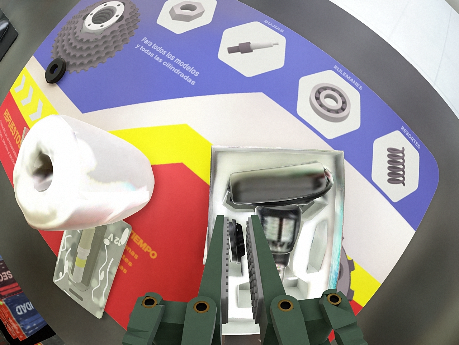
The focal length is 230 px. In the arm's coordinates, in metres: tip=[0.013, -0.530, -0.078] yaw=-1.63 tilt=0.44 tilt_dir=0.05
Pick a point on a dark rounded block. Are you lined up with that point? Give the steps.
Dark rounded block: pixel (312, 187)
Spot straight below the gripper: (237, 229)
Gap right in the picture: about 0.053 m
Gap up in the picture: about 0.030 m
Picture right, in the arm's axes = (cos(yaw), sin(yaw)) = (cos(-1.63), sin(-1.63)) = (-0.059, -0.998)
Picture up, in the arm's axes = (-sin(yaw), cos(yaw)) = (0.998, -0.059)
Move = gap right * picture right + gap up * picture up = 0.053 * (-0.059, -0.998) + 0.030 * (0.998, -0.059) = (0.027, -0.055) m
Target = tip + move = (0.013, -0.530) + (0.027, -0.055) = (0.040, -0.585) m
Length of the move = sqrt(0.027^2 + (-0.055)^2) = 0.061 m
Lined up (within 0.02 m)? 0.061 >= 0.02, so no
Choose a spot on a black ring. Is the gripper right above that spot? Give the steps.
Black ring: pixel (60, 62)
Spot straight below the gripper: (237, 229)
Gap right in the picture: about -0.242 m
Gap up in the picture: about 0.198 m
Picture right, in the arm's axes = (cos(yaw), sin(yaw)) = (cos(-1.63), sin(-1.63)) = (-0.059, -0.998)
Picture up, in the arm's axes = (-sin(yaw), cos(yaw)) = (0.998, -0.059)
Move = gap right * picture right + gap up * picture up = -0.242 * (-0.059, -0.998) + 0.198 * (0.998, -0.059) = (0.212, 0.230) m
Target = tip + move = (0.013, -0.530) + (0.212, 0.230) = (0.225, -0.300) m
Length of the move = sqrt(0.212^2 + 0.230^2) = 0.313 m
Lined up (within 0.02 m)? 0.313 >= 0.02, so no
